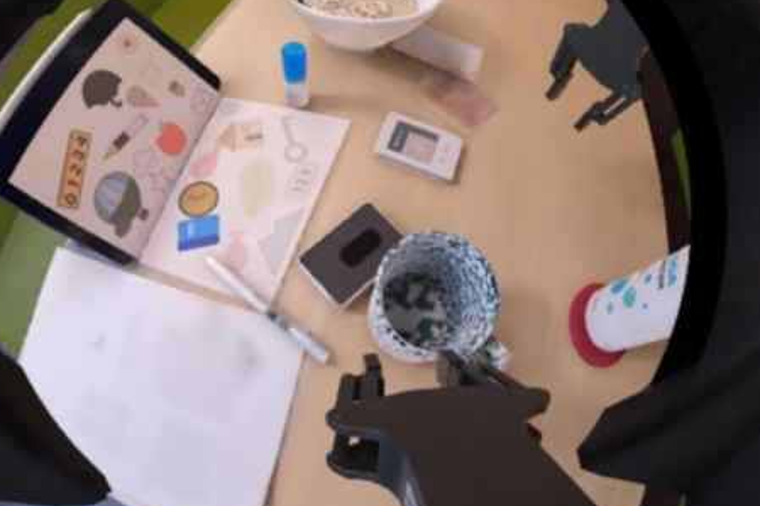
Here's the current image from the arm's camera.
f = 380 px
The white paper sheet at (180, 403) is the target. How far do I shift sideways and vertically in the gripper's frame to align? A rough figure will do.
left by 17 centimetres; down by 8 centimetres
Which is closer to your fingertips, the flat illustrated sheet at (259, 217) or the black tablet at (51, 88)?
the flat illustrated sheet
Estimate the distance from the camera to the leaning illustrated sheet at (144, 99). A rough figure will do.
around 35 centimetres
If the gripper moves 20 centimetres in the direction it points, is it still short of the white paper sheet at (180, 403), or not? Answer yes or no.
no
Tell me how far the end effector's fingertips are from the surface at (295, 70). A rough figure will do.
around 30 centimetres
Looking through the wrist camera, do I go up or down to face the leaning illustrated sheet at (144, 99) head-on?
up
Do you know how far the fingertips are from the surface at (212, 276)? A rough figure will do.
around 21 centimetres
